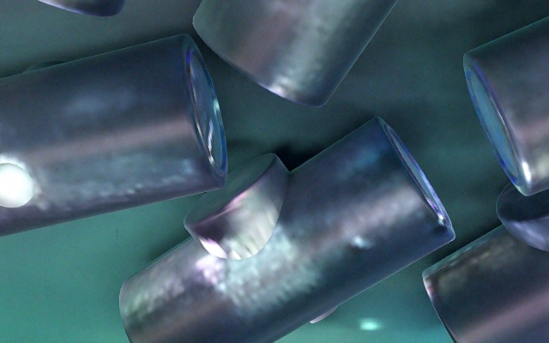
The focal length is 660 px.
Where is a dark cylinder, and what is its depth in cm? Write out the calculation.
Position in the image: (275, 239)
Opposite edges: (127, 336), (415, 161)
Apparent size = √((415 - 127)² + (336 - 161)²) = 337 px
True size ≈ 11.1 cm
Depth = focal length · true size / apparent size = 660 · 11.1 / 337 = 21.7 cm
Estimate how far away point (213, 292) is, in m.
0.213
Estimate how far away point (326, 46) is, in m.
0.176
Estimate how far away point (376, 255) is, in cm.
20.3
